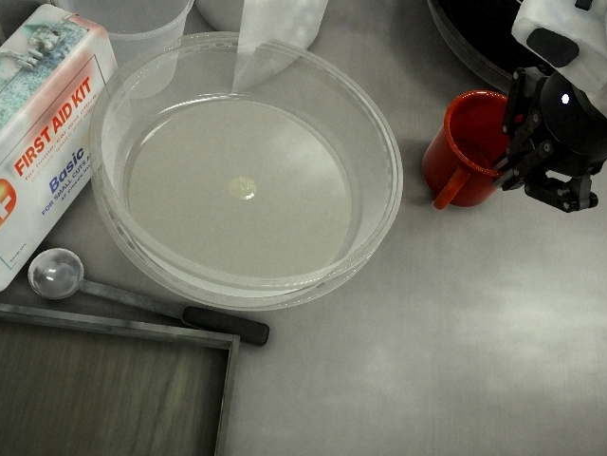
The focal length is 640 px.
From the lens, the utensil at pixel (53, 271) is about 54.0 cm away.
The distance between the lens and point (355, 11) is 71.8 cm.
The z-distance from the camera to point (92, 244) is 55.9 cm.
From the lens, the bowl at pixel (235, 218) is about 56.3 cm away.
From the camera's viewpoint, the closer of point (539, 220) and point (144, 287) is point (144, 287).
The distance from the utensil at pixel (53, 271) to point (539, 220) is 46.5 cm.
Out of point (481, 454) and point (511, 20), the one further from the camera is point (511, 20).
